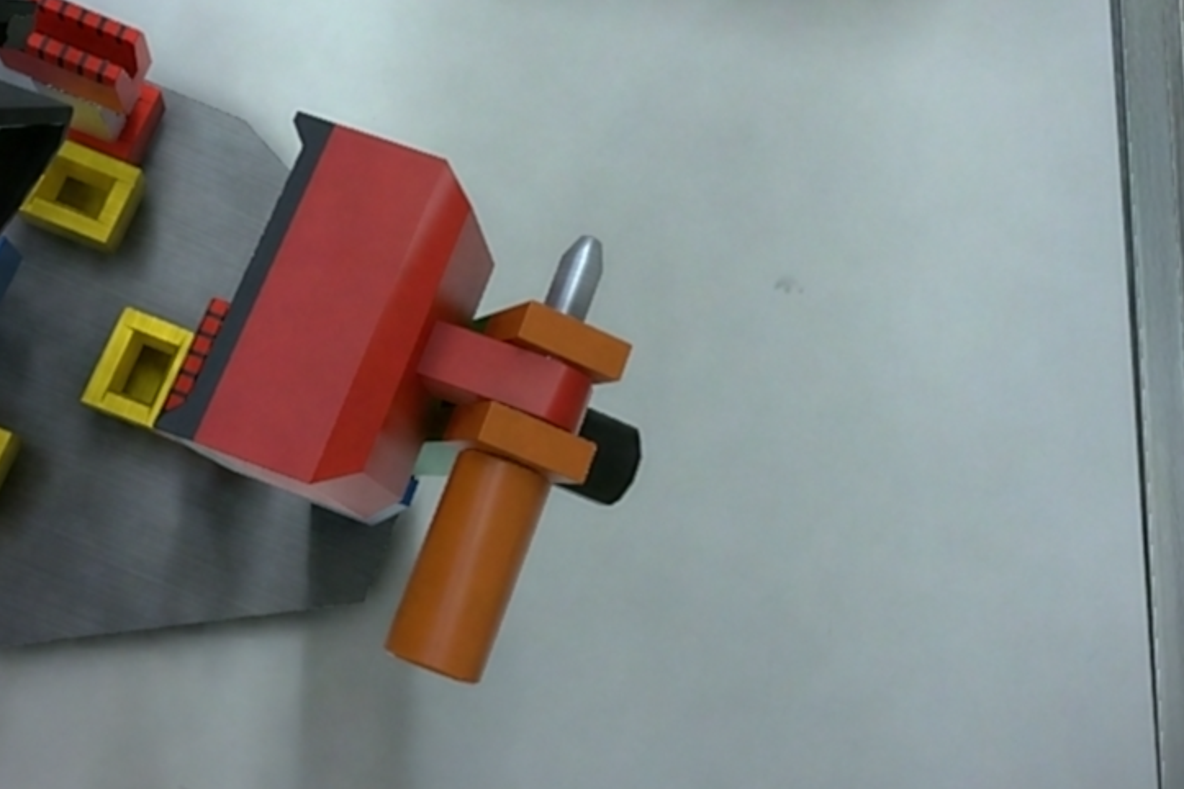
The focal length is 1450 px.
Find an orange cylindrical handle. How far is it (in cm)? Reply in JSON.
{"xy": [498, 506], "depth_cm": 24.2}
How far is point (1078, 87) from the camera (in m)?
0.629
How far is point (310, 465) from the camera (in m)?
0.230
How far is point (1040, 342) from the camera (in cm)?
59.5
